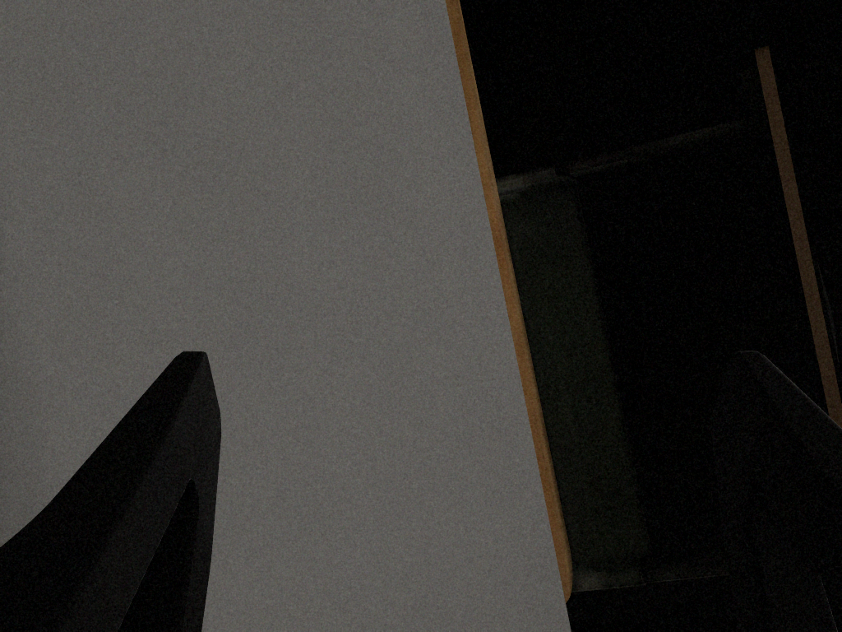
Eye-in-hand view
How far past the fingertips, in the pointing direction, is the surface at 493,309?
30.7 cm

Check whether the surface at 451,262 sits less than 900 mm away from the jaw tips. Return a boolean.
true

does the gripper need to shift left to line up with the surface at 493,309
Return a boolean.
false

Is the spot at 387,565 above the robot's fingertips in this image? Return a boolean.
false

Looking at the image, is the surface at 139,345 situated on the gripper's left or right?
left

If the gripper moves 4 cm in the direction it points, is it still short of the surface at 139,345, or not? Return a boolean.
true

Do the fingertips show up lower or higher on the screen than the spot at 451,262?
lower

